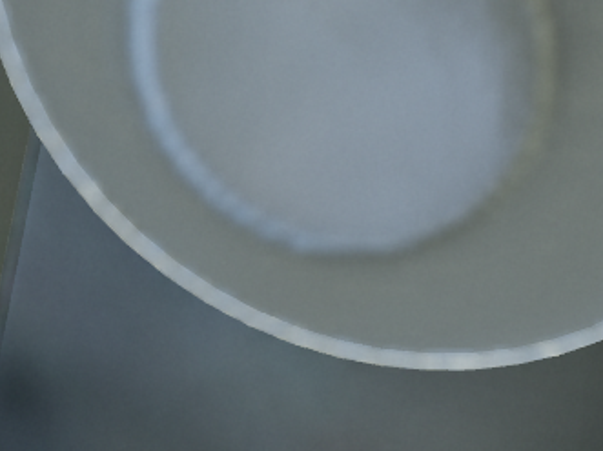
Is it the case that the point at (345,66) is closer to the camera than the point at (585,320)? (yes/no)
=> No
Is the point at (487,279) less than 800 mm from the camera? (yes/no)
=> Yes
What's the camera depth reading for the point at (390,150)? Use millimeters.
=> 392 mm
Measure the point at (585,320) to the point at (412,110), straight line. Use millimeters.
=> 107 mm
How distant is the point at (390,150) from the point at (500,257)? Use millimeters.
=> 45 mm
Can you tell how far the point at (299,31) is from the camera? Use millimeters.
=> 393 mm
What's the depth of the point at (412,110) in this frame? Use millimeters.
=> 396 mm
